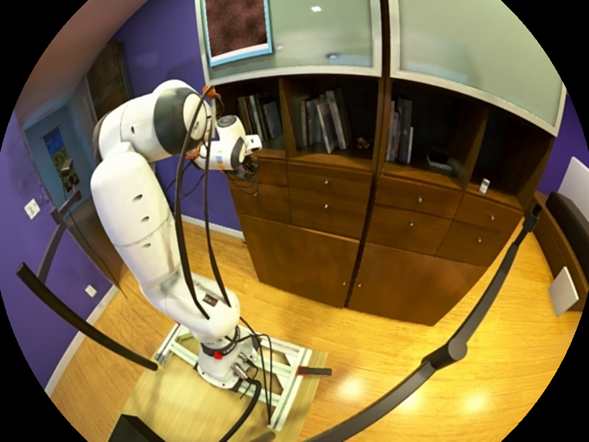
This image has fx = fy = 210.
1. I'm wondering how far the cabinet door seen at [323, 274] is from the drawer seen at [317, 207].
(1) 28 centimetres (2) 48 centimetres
(2) 48 centimetres
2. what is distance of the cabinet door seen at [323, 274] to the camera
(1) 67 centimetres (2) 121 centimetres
(2) 121 centimetres
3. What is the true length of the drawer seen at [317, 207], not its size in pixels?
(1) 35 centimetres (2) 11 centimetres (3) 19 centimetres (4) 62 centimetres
(1) 35 centimetres
